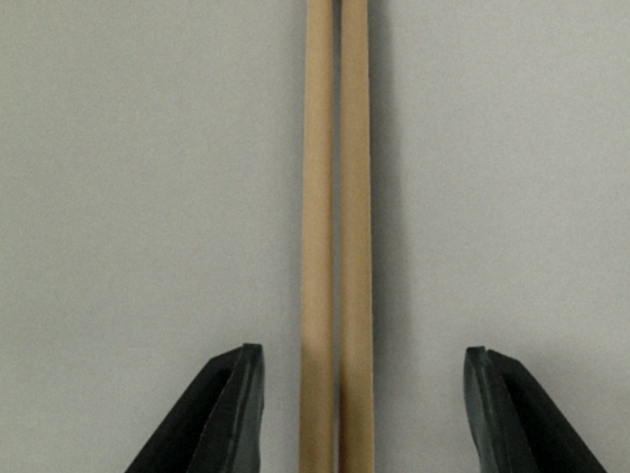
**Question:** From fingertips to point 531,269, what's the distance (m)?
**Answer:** 0.047 metres

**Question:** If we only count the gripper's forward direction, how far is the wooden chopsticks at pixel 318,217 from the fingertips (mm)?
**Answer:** 25 millimetres

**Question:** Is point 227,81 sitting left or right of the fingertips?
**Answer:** left

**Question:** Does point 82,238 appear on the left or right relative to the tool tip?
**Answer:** left

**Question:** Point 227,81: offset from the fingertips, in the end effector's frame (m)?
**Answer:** 0.029 metres left, then 0.034 metres up, then 0.056 metres forward

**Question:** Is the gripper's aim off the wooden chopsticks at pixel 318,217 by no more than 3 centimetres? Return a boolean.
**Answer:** true

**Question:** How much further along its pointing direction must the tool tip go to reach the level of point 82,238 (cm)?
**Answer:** 3.7 centimetres

